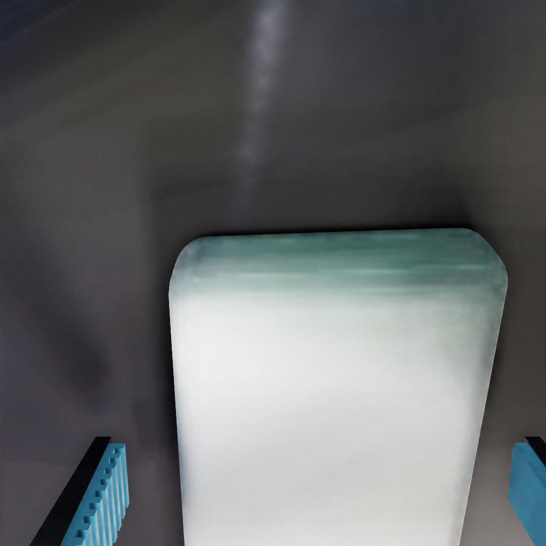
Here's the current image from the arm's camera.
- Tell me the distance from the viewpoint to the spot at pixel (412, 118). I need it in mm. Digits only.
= 132
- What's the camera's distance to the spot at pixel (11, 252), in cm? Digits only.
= 14.1
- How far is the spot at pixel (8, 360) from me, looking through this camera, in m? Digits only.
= 0.154
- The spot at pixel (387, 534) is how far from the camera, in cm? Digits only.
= 14.8
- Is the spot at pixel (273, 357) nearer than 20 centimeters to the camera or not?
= yes
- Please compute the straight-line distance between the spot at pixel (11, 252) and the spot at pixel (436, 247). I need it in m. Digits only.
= 0.094
